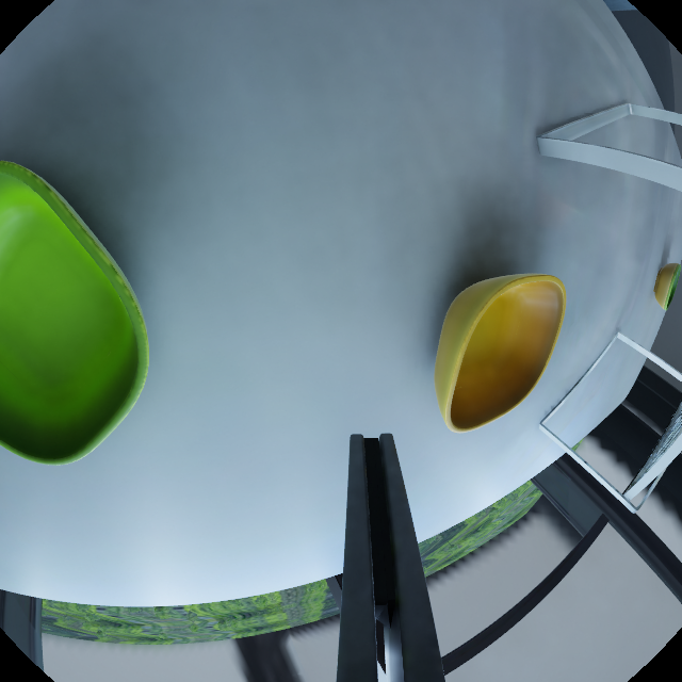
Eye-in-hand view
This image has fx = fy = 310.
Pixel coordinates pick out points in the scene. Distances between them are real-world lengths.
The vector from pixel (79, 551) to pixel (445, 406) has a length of 0.30 m.
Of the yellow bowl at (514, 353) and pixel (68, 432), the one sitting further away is the yellow bowl at (514, 353).
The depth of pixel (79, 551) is 0.14 m.
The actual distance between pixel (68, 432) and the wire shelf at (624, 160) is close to 0.27 m.
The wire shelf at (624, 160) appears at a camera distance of 0.08 m.
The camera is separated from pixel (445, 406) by 0.14 m.
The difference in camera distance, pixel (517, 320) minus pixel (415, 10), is 0.10 m.
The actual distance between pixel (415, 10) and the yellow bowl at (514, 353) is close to 0.21 m.
